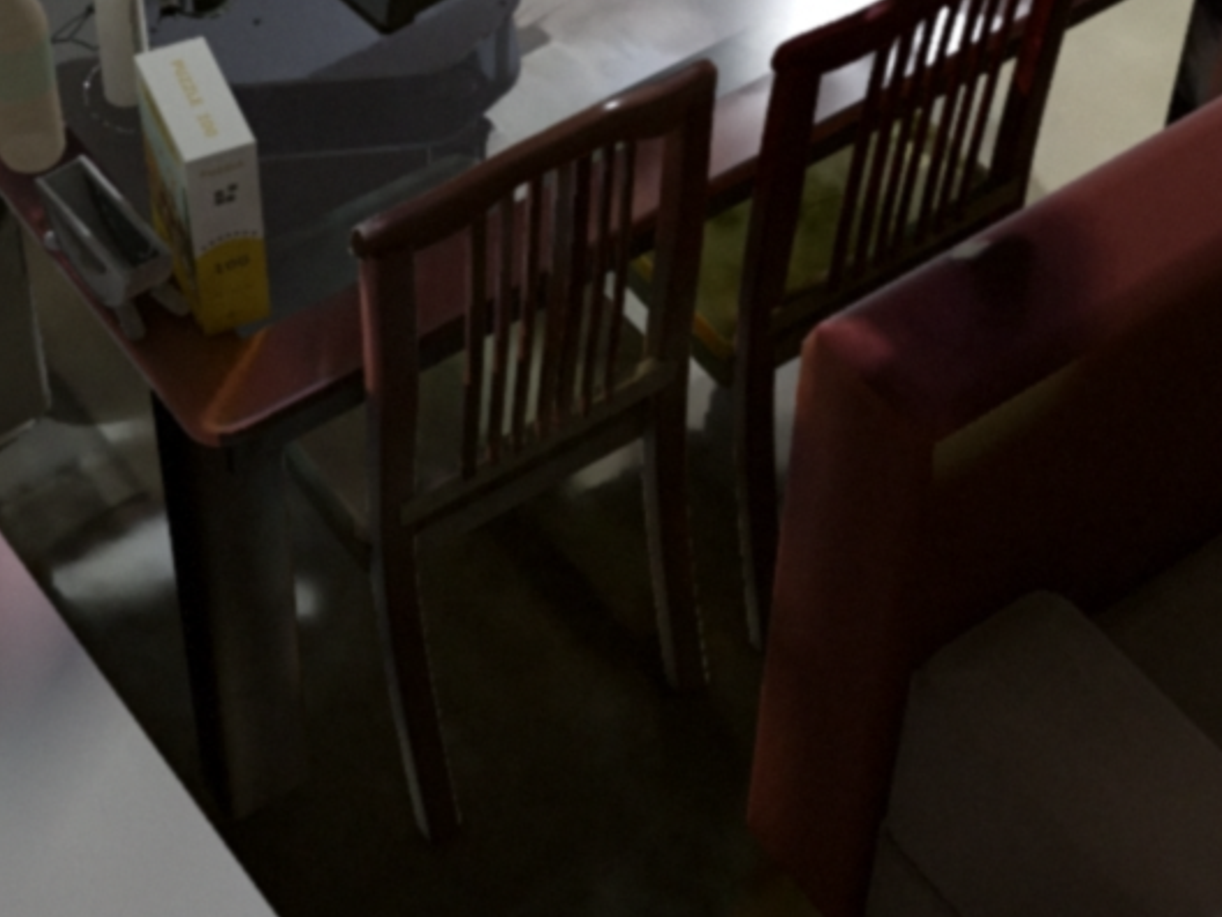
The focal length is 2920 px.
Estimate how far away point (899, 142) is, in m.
3.285
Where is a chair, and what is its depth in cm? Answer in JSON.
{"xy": [551, 399], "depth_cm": 322.2}
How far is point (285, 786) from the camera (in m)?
3.572
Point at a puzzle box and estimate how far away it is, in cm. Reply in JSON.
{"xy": [186, 135], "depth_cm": 290.2}
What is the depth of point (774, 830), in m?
3.485
